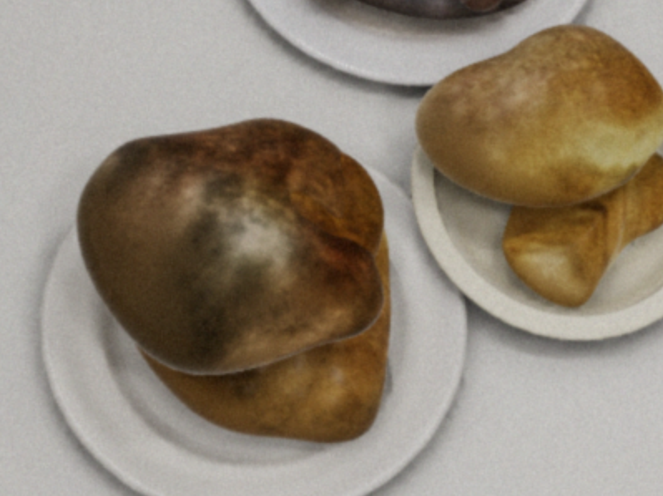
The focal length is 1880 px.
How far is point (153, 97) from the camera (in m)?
0.89
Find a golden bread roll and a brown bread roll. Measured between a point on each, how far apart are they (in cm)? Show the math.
Golden bread roll: pixel (584, 93), depth ≈ 82.2 cm
Brown bread roll: pixel (175, 221), depth ≈ 76.4 cm
Difference across the image ≈ 18.1 cm
Depth difference = 82.2 − 76.4 = 5.8 cm
Total distance = √(difference across the image² + depth difference²) = √(18.1² + 5.8²) = 19.0 cm
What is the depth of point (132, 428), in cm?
81.3
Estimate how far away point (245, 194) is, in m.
0.77
